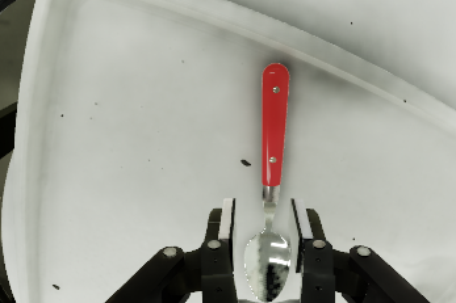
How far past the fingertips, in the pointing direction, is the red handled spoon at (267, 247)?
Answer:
6.7 centimeters
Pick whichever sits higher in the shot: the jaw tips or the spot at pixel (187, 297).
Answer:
the jaw tips
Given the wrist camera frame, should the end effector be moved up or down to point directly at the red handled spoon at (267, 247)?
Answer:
down
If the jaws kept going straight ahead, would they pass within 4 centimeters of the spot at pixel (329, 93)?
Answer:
no
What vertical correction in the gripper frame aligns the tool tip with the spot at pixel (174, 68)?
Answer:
6.7 centimeters up
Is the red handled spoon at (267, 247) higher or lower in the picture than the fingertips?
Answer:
lower
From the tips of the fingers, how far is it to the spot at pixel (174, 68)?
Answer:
11.3 centimeters
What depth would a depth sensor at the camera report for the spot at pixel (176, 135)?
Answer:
24.2 centimeters
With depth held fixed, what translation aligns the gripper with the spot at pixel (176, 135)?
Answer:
6.0 centimeters to the left; 1.9 centimeters up
